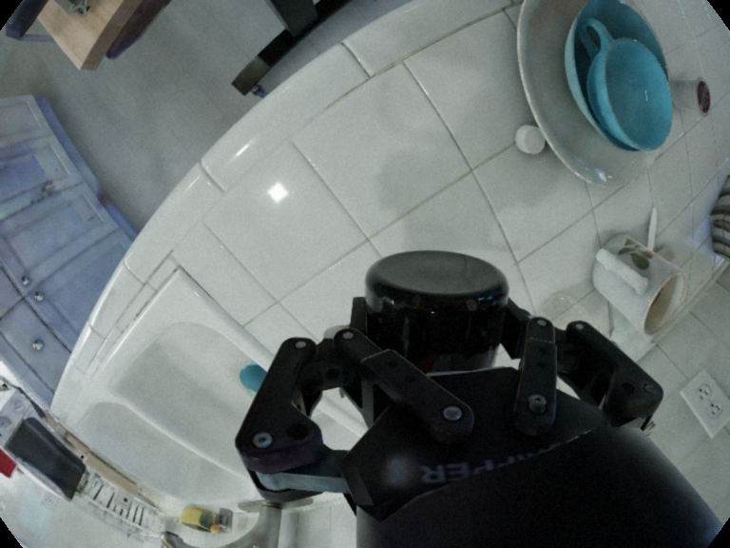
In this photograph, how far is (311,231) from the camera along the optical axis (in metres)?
0.263

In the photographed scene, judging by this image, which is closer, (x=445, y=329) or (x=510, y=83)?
(x=445, y=329)

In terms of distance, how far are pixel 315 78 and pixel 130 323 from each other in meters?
0.357

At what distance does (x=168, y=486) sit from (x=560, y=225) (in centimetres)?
114.6

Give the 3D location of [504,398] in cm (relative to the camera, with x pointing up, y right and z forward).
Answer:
(-3.8, 4.3, 8.0)

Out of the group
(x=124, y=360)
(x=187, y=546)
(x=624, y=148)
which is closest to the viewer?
(x=624, y=148)

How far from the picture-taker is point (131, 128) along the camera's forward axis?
93.2 cm

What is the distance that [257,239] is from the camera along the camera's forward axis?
26.3 centimetres

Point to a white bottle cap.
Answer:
(534, 141)

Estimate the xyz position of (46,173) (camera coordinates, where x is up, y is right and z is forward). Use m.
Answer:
(0.419, -1.331, 0.699)

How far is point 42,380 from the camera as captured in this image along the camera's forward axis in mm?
470

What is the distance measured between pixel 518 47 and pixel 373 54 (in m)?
0.114

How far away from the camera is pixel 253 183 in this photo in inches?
9.40

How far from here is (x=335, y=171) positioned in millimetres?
239

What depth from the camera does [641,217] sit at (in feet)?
0.871

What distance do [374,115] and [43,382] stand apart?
1038mm

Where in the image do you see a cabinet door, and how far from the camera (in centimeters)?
(78,225), 81.3 centimeters

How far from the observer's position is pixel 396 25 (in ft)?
0.589

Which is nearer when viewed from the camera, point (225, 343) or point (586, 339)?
point (586, 339)

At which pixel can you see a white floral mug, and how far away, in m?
[623,283], 0.243 m
